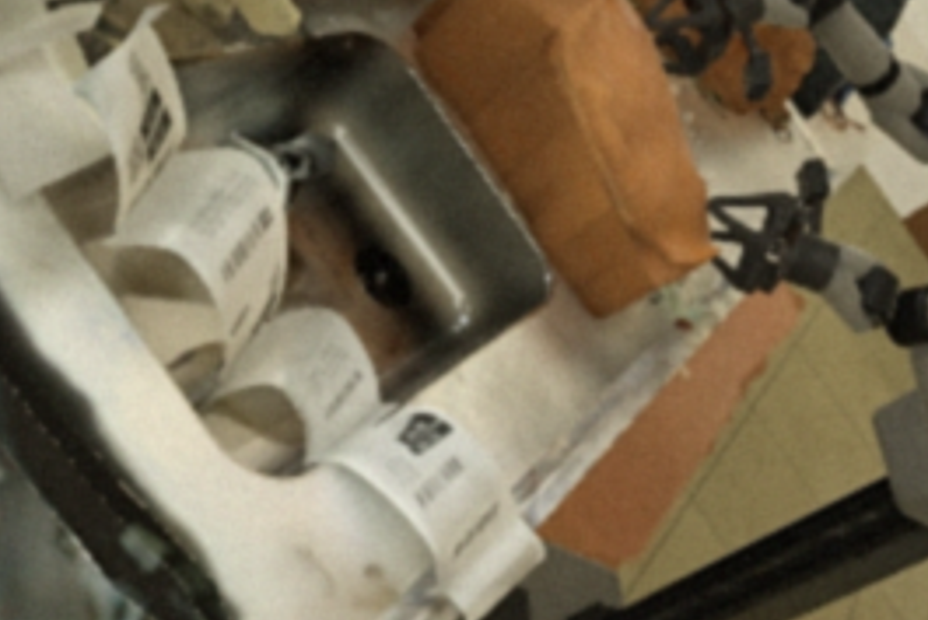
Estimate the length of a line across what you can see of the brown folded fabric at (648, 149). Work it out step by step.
True size: about 27.3 cm
Edges: (587, 0), (695, 262)
Size in pixels = sqrt((695 - 587)^2 + (262 - 0)^2) = 283 px
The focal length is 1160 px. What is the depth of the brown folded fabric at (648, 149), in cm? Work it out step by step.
Depth = focal length * true size / size in pixels = 1160 * 27.3 / 283 = 111.9 cm
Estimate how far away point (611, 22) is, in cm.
116.7
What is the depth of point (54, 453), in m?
0.591
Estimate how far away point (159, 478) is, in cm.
64.1
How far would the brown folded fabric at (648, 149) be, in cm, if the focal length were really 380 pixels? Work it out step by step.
Depth = focal length * true size / size in pixels = 380 * 27.3 / 283 = 36.7 cm
